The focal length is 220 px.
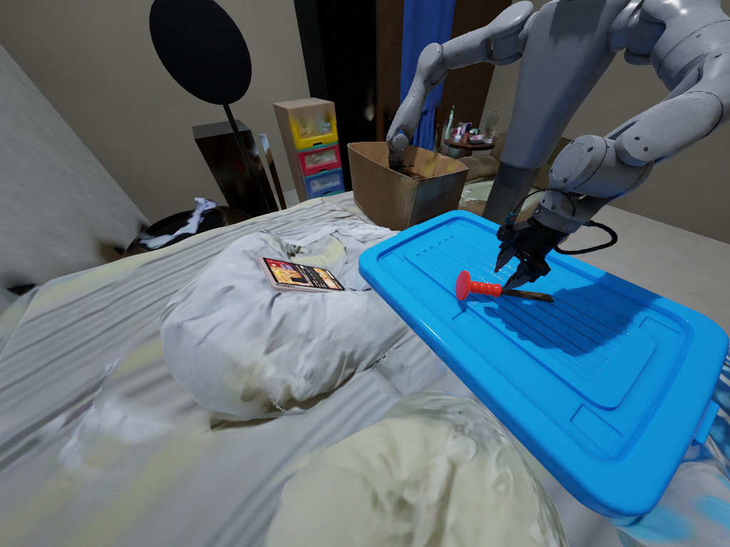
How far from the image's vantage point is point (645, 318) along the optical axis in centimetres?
50.7

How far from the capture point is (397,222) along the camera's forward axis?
92.4cm

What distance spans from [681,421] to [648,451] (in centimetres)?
8.9

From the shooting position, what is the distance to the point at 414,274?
0.651 meters

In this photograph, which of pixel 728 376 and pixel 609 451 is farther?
pixel 728 376

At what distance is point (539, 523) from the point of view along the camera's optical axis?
0.939 ft

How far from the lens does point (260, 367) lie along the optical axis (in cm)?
47.4

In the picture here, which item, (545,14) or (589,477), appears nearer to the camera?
(589,477)

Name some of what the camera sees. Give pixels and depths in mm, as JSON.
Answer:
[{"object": "red handled chisel", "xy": [462, 294], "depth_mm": 542}, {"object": "crumpled pale grey blanket", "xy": [206, 330], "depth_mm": 475}, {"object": "black fan stand", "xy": [217, 56], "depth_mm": 1143}, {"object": "tablet", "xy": [294, 273], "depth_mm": 680}]

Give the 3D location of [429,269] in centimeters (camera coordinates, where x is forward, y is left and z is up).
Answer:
(65.1, -18.9, 1.1)

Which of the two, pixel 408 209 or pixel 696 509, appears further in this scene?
pixel 408 209

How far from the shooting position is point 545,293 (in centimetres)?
56.6

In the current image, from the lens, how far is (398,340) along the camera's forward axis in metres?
0.542

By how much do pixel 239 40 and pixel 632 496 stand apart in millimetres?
2046

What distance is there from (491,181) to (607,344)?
170.1 cm

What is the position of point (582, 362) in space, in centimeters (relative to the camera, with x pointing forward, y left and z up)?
(44.5, -43.5, -17.9)

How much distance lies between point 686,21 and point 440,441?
0.933m

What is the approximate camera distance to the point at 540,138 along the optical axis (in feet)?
2.482
